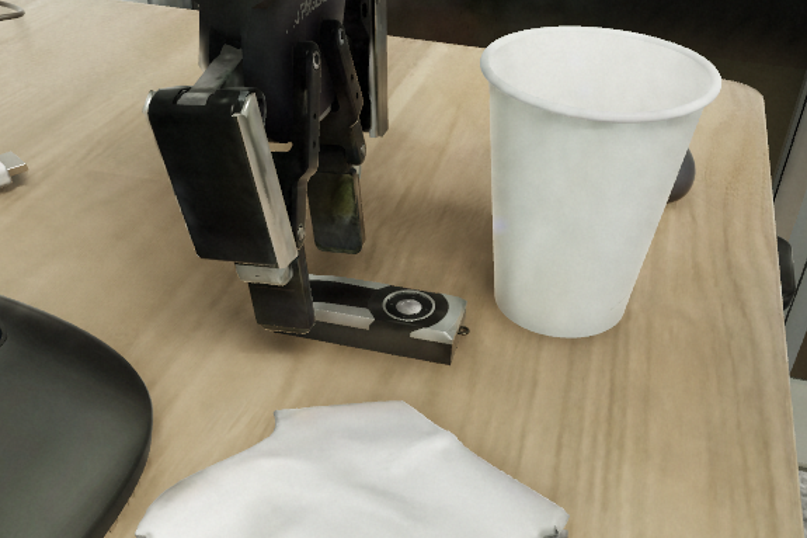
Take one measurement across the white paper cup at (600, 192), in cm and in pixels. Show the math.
Physical size ~ 12.6 cm
Opposite edges: (600, 28), (600, 332)
Size in pixels = 332 - 28 = 304 px
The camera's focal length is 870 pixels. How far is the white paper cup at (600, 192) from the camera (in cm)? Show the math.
Distance from the camera = focal length * physical size / size in pixels = 870 * 12.6 / 304 = 36.1 cm
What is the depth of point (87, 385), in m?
0.304
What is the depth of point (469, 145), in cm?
51.7
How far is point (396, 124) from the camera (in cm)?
53.7
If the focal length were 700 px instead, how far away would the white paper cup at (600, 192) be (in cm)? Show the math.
Distance from the camera = focal length * physical size / size in pixels = 700 * 12.6 / 304 = 29.0 cm
